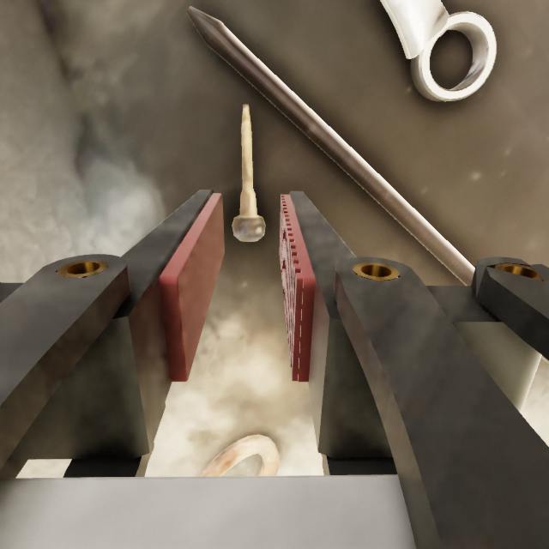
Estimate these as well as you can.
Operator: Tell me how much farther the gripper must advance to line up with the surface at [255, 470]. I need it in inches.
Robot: 1.1 inches or so.
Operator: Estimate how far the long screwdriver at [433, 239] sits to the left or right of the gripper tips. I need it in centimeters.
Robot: About 7.0 centimeters to the right, I think.
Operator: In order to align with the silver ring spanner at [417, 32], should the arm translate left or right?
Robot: Right, no doubt.
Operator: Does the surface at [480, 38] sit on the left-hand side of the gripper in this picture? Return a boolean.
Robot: false
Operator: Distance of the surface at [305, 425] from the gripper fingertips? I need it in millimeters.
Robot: About 124 millimeters straight-line.
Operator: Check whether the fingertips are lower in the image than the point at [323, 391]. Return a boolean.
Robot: False.
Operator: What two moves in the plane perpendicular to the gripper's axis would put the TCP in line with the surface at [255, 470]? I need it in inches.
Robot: It's 0.1 inches to the left and 6.0 inches down.
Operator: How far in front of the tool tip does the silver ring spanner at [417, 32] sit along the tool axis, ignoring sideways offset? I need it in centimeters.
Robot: 1.6 centimeters more.
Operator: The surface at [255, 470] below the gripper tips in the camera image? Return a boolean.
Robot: True.
